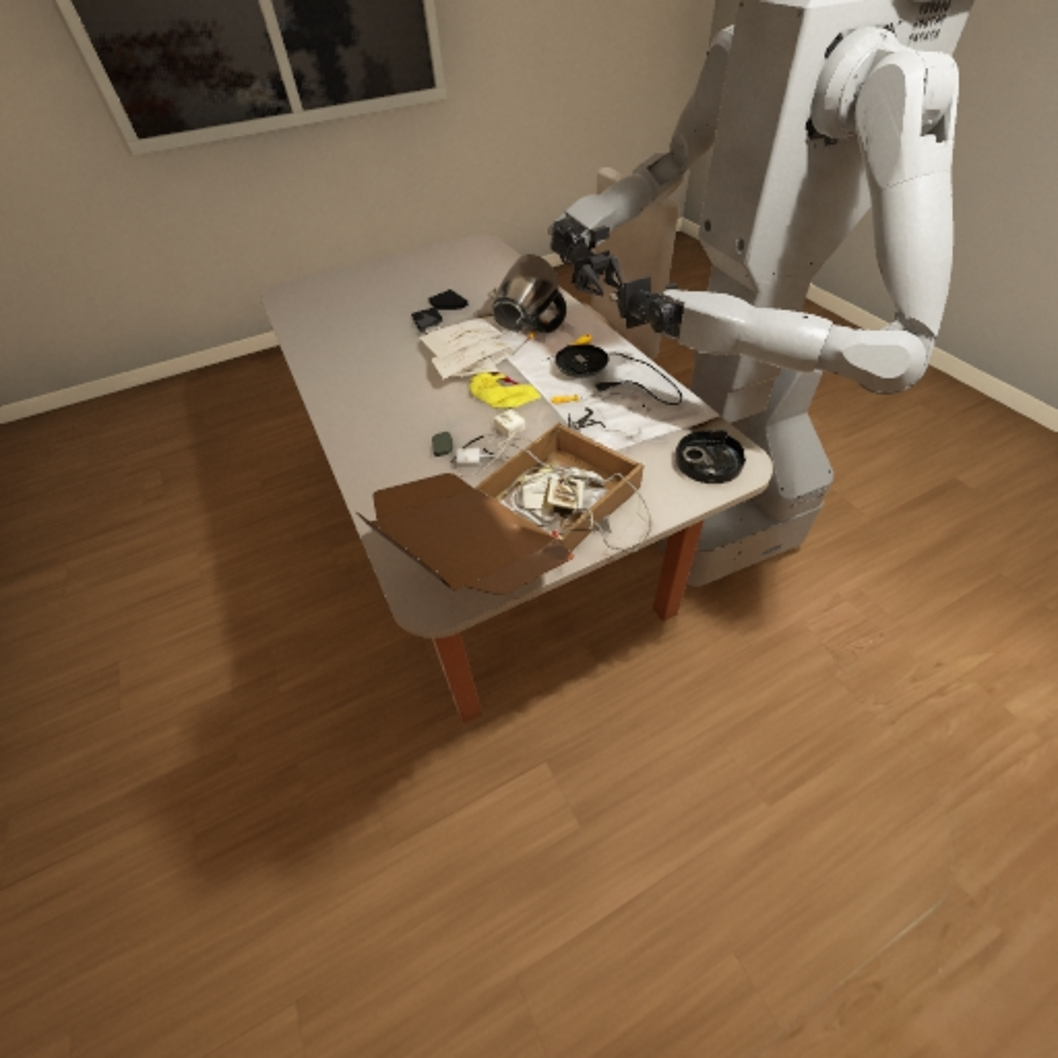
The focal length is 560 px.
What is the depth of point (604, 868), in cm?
138.3
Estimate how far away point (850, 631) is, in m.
1.779
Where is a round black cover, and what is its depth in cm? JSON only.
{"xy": [738, 447], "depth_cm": 126.6}
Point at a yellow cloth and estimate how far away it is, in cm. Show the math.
Pixel: (496, 393)
Edge pixels: (473, 381), (528, 402)
Span in pixels = sqrt((528 - 473)^2 + (402 - 381)^2) = 59 px
True span ≈ 16.0 cm
Distance = focal length * true span / span in pixels = 560 * 16.0 / 59 = 151.9 cm
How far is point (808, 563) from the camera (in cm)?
196.1
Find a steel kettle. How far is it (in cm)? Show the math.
Pixel: (532, 294)
Edge pixels: (514, 263), (537, 332)
Span in pixels = sqrt((537 - 514)^2 + (332 - 263)^2) = 73 px
True span ≈ 21.9 cm
Distance = focal length * true span / span in pixels = 560 * 21.9 / 73 = 168.0 cm
